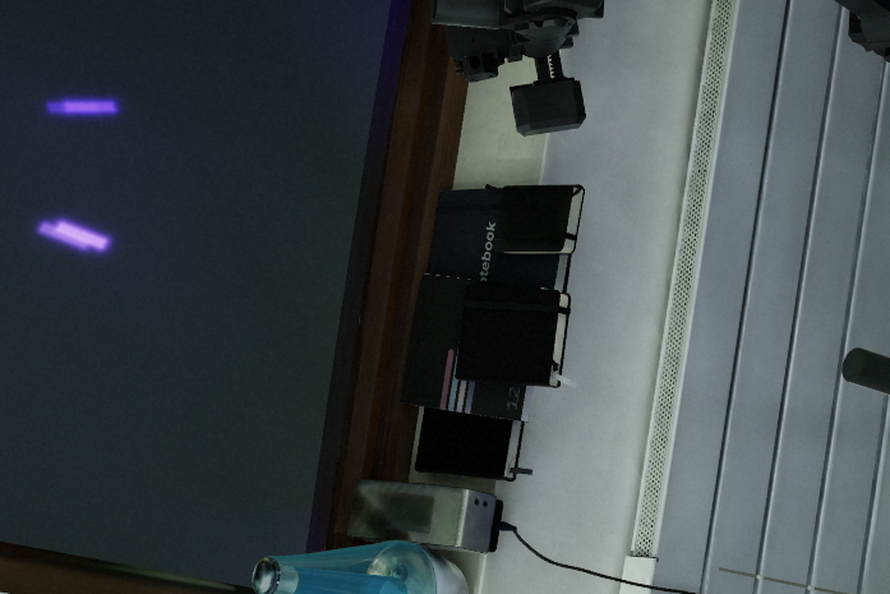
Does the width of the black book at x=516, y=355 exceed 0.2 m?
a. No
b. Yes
a
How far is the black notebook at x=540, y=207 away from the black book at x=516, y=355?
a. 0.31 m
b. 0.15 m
b
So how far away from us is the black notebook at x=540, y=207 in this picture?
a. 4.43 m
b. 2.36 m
a
